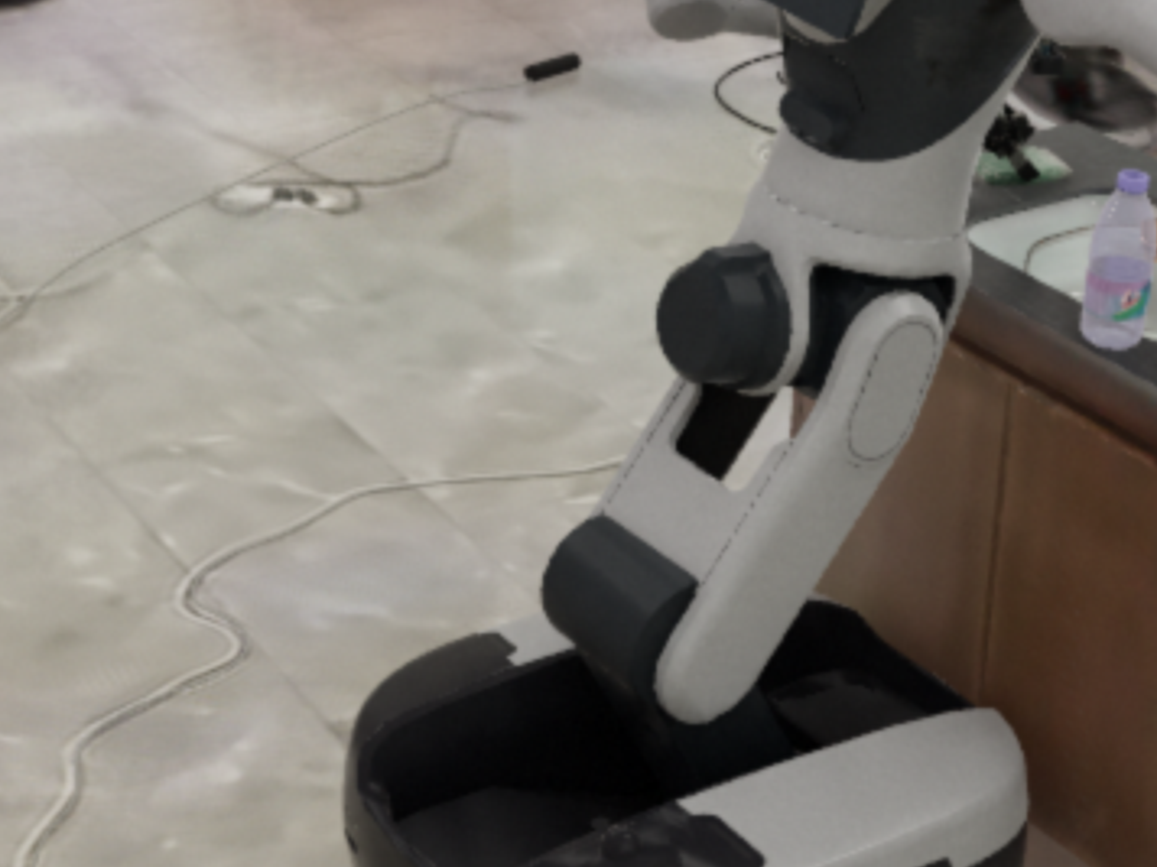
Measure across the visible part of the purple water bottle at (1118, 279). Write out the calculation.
Real size ≈ 17.5 cm
Endpoints: (1109, 346), (1131, 191)
Size in the image = √((1131 − 1109)² + (346 − 191)²) = 157 px
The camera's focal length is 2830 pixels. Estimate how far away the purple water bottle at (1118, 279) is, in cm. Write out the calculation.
Depth = focal length × real size ÷ size in the image = 2830 × 17.5 ÷ 157 = 315.4 cm
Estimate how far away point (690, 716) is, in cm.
299.0
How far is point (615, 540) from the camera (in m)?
3.031
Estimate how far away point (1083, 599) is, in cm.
320.8
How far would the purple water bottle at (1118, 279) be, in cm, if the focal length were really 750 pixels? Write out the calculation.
Depth = focal length × real size ÷ size in the image = 750 × 17.5 ÷ 157 = 83.6 cm
